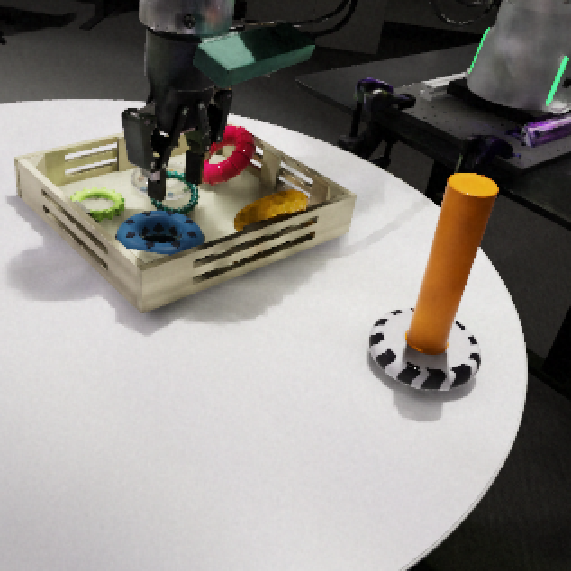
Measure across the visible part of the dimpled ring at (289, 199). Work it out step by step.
True span: about 8.5 cm
Edge pixels: (234, 219), (307, 195)
Span in pixels = sqrt((307 - 234)^2 + (219 - 195)^2) = 77 px
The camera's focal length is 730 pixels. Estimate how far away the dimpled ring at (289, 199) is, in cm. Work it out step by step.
Depth = focal length * true span / span in pixels = 730 * 8.5 / 77 = 80.6 cm
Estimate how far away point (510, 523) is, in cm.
185.5
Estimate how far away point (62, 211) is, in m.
0.80
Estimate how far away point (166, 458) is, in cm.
57.6
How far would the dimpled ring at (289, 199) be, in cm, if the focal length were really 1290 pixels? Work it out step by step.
Depth = focal length * true span / span in pixels = 1290 * 8.5 / 77 = 142.4 cm
